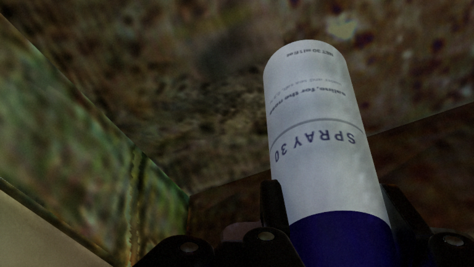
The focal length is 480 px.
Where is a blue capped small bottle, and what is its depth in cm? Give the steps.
Position in the image: (313, 130)
Edge pixels: (269, 155), (364, 129)
Size in the image = sqrt((364 - 269)**2 + (155 - 129)**2) = 98 px
Real size ~ 3.4 cm
Depth = focal length * real size / size in the image = 480 * 3.4 / 98 = 16.7 cm
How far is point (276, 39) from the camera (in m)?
0.245
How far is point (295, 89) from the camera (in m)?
0.177
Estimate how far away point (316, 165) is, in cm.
15.1
